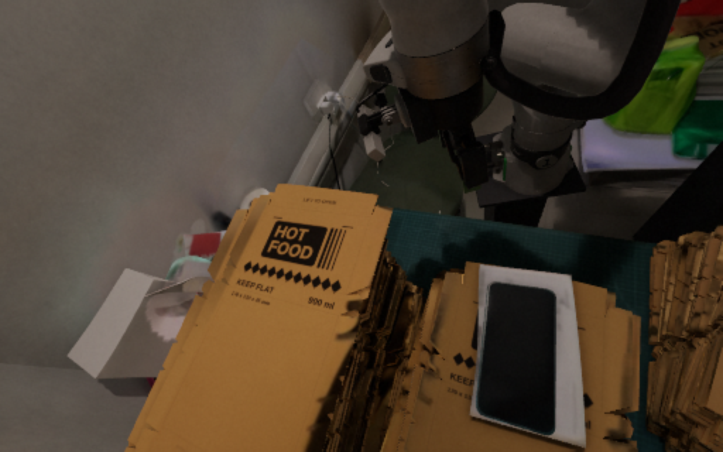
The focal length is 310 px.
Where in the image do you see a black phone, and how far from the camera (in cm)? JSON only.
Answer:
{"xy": [516, 319], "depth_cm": 39.0}

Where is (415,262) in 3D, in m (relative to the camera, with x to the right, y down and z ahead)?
(0.138, 0.091, 0.775)

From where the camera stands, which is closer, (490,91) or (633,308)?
(633,308)

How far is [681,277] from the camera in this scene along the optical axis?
553 millimetres

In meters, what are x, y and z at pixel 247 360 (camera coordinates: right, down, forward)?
(-0.132, 0.157, 0.355)

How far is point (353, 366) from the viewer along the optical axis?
14.72 inches

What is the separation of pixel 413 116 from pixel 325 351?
0.902ft

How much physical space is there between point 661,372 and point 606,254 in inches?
9.17

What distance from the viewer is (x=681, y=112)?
4.054ft

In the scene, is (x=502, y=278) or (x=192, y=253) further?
(x=192, y=253)

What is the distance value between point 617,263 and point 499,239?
22.9 cm

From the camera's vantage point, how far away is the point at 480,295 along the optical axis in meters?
0.423

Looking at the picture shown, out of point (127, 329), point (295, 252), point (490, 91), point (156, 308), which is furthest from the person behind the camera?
point (490, 91)

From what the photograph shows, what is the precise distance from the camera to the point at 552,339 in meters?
0.368

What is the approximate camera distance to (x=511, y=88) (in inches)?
12.06

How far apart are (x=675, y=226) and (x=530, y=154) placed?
839 millimetres

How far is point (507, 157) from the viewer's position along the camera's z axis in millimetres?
730

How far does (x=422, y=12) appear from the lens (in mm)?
237
